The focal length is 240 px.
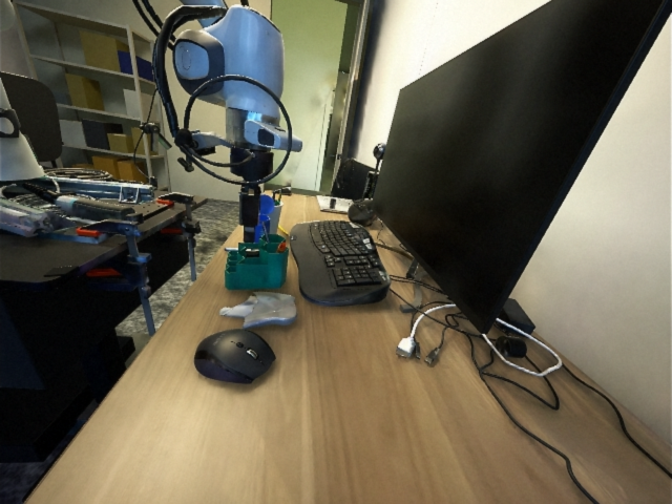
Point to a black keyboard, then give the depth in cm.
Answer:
(354,258), 60.3 cm

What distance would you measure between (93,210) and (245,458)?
587 mm

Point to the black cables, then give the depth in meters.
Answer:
(586, 494), 0.246 meters

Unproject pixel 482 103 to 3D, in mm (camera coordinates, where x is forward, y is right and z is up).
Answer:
(396, 245, 249)

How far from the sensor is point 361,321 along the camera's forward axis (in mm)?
462

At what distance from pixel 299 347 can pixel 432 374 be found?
215 millimetres

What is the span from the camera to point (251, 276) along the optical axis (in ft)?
1.590

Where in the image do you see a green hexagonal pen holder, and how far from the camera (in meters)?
(264, 275), 0.493 meters

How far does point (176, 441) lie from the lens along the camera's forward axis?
0.244 meters

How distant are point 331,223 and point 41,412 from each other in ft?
3.485

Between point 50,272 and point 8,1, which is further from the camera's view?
point 8,1

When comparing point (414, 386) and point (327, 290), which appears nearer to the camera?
point (414, 386)

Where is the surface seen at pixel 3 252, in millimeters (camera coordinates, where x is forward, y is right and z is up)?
(400, -561, -1)

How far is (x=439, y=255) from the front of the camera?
0.461m

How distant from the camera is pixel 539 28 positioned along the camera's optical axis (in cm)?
30.9

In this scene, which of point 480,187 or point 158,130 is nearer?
point 480,187

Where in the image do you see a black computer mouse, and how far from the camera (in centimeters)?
[245, 352], 31.4 centimeters

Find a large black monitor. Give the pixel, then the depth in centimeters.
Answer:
(536, 76), 30.4 centimeters

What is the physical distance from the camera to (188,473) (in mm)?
224

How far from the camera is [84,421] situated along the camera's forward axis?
0.782 meters

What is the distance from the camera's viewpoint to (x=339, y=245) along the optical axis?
67.9cm

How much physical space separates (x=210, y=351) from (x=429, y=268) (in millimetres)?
412
